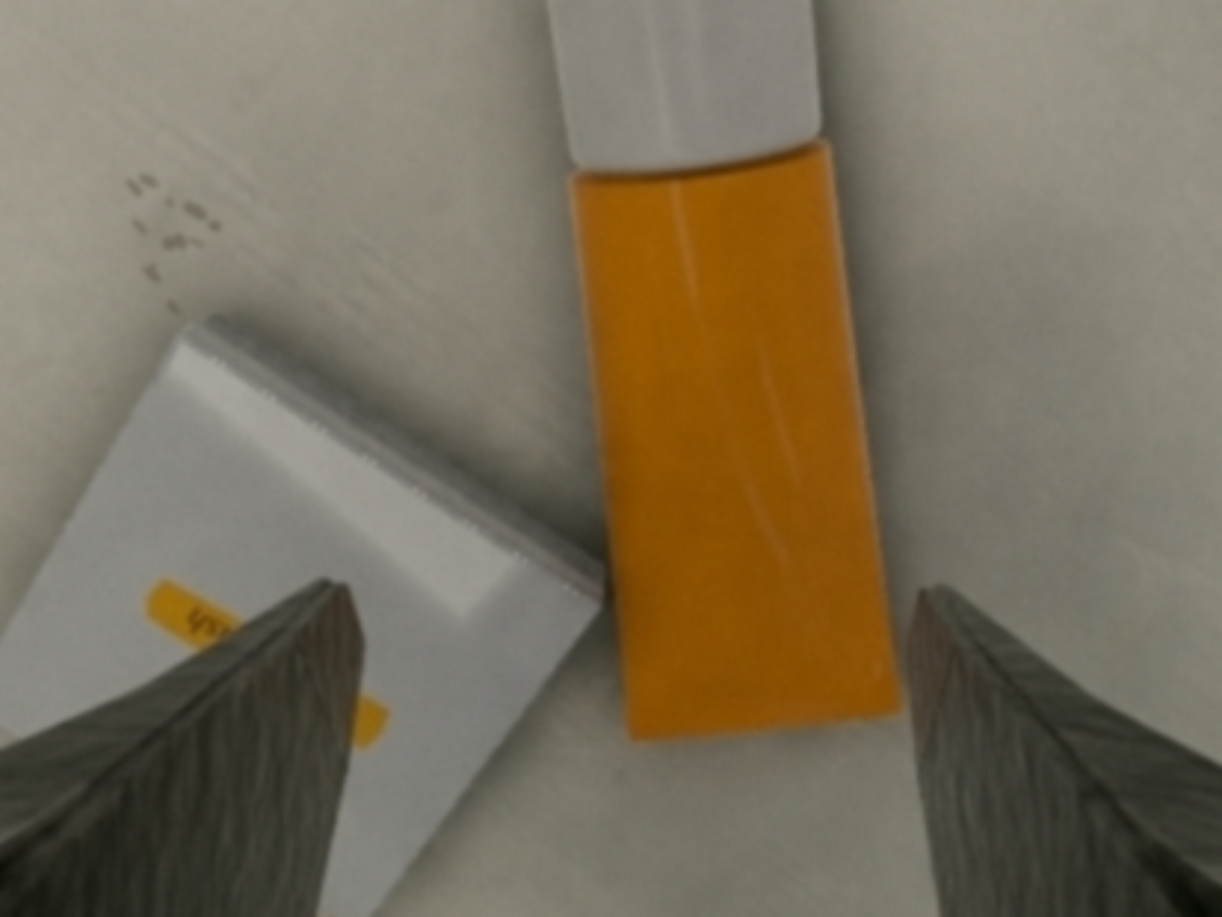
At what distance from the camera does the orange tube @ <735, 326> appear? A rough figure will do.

20 centimetres.

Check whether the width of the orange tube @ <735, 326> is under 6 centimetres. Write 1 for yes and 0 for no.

1

